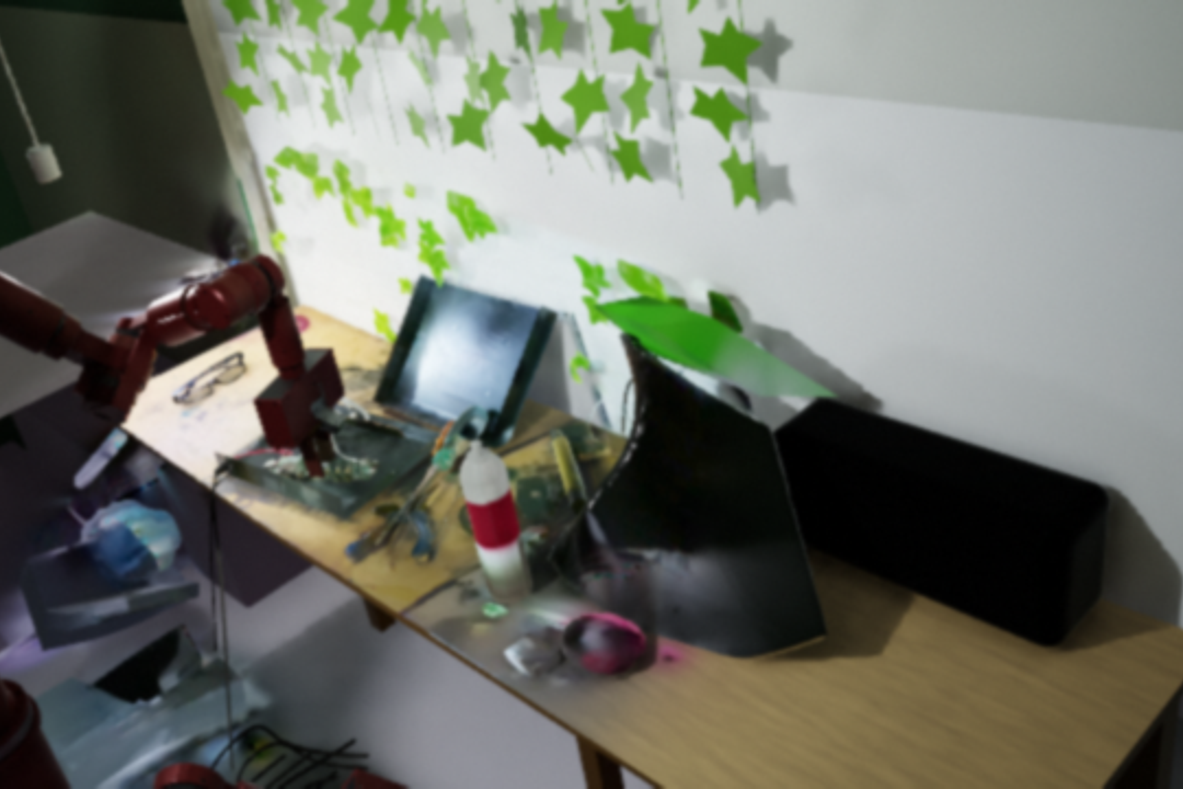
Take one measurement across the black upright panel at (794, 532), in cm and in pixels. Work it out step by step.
True span ≈ 50.2 cm
Opposite edges: (608, 473), (1079, 623)
Span in pixels = √((1079 - 608)² + (623 - 473)²) = 494 px
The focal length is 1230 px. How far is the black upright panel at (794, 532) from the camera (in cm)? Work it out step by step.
Distance from the camera = focal length · true span / span in pixels = 1230 · 50.2 / 494 = 125.0 cm
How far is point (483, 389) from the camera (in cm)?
178.3
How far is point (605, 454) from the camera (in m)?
1.650
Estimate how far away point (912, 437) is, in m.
1.295
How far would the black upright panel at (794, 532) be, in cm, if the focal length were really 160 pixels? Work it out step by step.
Distance from the camera = focal length · true span / span in pixels = 160 · 50.2 / 494 = 16.3 cm
